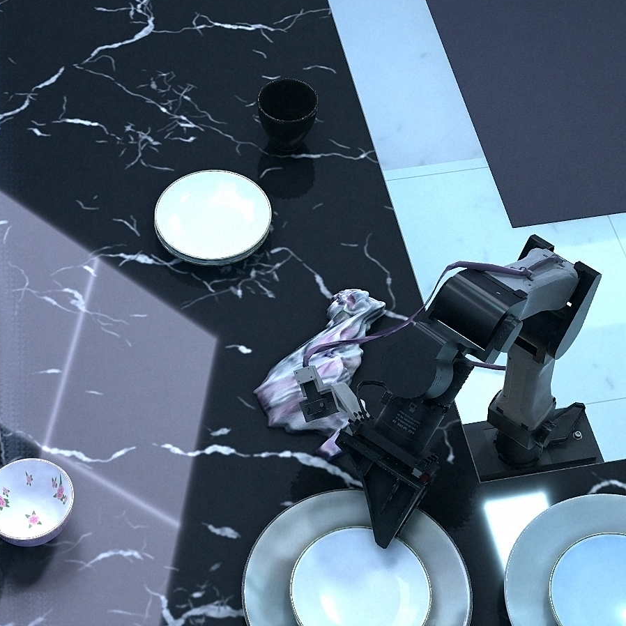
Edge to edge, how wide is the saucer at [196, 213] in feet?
0.5 ft
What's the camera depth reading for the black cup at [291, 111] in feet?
5.9 ft
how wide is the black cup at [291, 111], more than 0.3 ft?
no
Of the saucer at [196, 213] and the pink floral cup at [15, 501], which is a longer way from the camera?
the saucer
